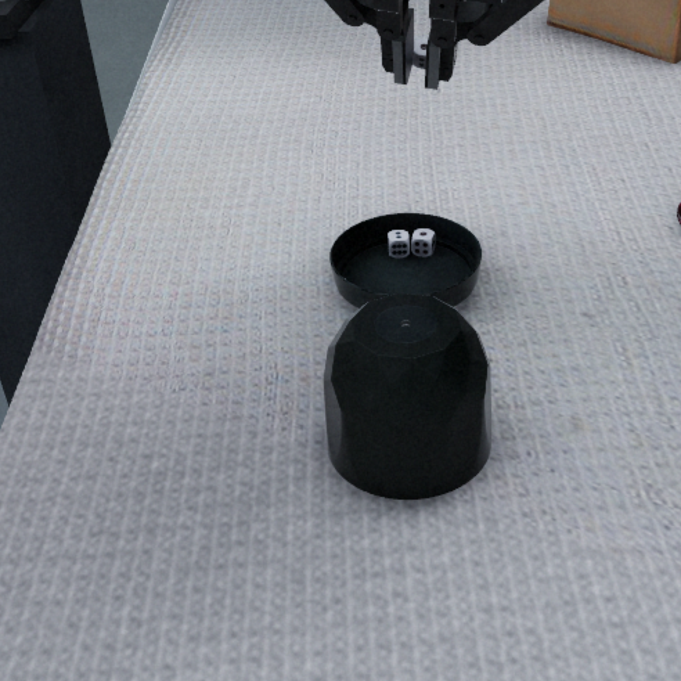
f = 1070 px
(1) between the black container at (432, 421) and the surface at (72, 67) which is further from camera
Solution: The surface at (72, 67) is more distant.
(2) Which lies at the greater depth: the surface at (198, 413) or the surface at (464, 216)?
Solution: I'd go with the surface at (464, 216).
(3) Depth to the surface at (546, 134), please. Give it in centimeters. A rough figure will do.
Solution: I'd estimate 71 centimeters.
